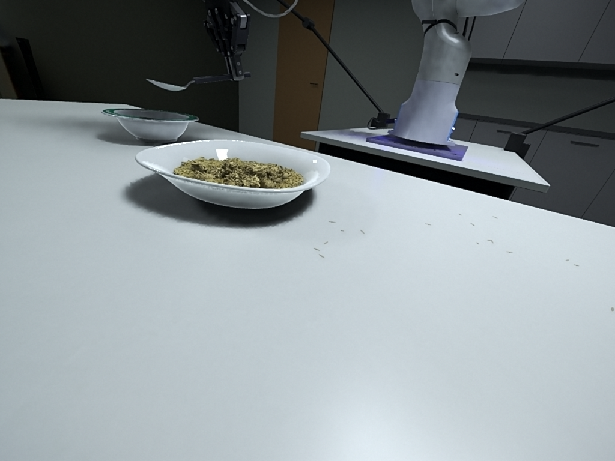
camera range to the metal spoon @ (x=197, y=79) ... 45 cm.
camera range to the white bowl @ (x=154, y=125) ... 46 cm.
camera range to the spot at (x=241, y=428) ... 10 cm.
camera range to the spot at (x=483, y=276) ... 22 cm.
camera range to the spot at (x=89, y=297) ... 15 cm.
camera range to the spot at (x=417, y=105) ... 66 cm.
